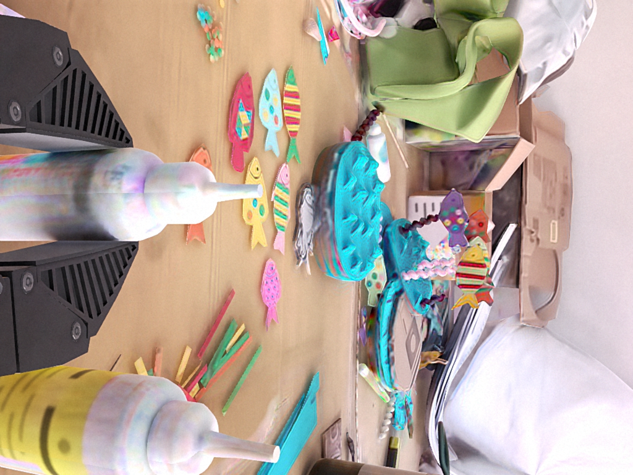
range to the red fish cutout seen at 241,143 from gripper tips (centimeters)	22.1
